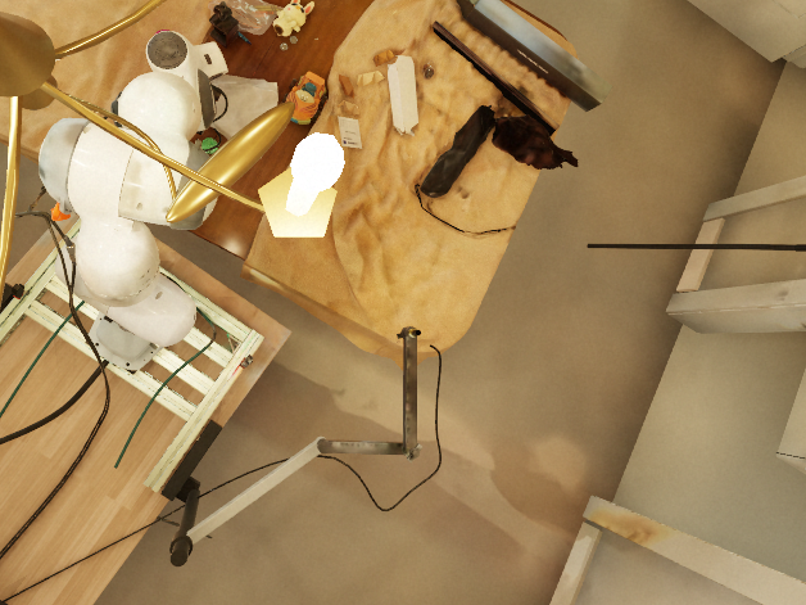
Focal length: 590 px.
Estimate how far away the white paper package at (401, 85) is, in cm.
147.9
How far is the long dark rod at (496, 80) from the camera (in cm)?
160.1
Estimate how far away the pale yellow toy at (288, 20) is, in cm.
149.8
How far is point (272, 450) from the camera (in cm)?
207.4
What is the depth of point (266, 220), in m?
1.428
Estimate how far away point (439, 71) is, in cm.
157.2
